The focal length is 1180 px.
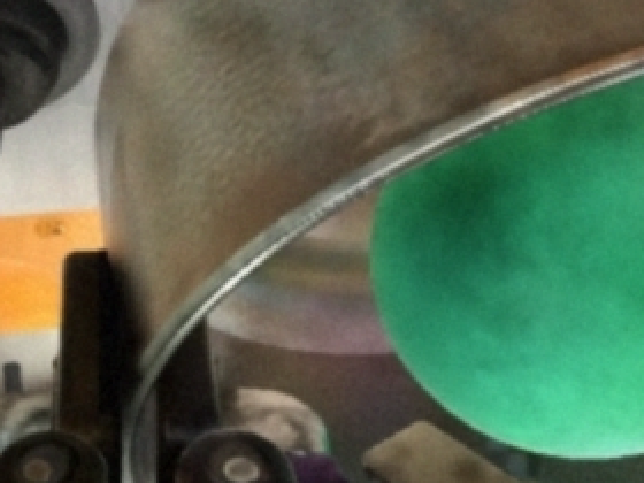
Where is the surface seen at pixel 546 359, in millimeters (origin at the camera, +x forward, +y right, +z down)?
(162, 28, 15)

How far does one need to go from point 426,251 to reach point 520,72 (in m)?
0.062

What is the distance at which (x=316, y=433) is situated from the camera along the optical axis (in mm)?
132

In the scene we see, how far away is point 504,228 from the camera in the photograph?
0.526 feet

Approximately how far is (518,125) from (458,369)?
3.4 cm

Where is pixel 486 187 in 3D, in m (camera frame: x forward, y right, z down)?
(0.163, 0.021, -0.007)

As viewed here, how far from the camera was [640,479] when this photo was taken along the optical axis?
214 millimetres

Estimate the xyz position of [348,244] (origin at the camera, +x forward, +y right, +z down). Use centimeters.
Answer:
(22.4, 0.4, 0.1)

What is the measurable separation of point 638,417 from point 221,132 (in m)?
0.074

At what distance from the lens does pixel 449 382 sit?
0.568ft

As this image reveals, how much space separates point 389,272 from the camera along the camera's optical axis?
0.575ft

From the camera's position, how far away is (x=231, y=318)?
0.210 metres

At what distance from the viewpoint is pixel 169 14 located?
141mm

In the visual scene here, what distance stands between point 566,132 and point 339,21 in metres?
0.052

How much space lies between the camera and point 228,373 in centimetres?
20.1

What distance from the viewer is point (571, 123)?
0.163 meters
